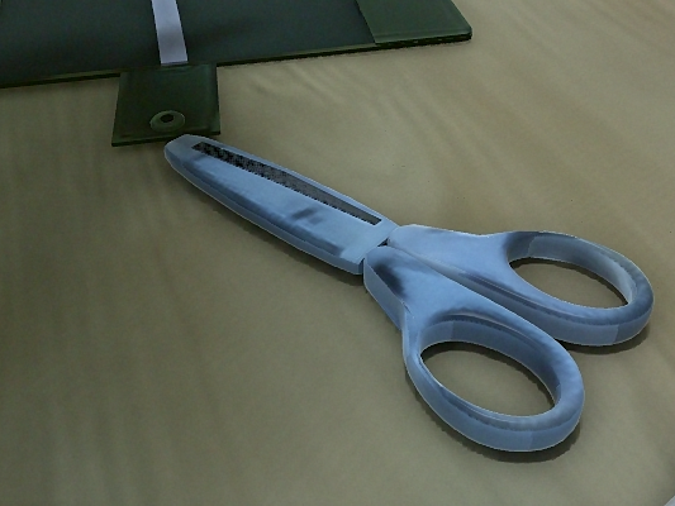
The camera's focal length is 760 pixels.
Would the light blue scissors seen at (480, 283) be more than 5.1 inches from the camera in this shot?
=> yes
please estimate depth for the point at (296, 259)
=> 7.4 inches
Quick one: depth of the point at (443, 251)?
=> 7.0 inches
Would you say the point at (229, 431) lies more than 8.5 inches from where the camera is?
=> no
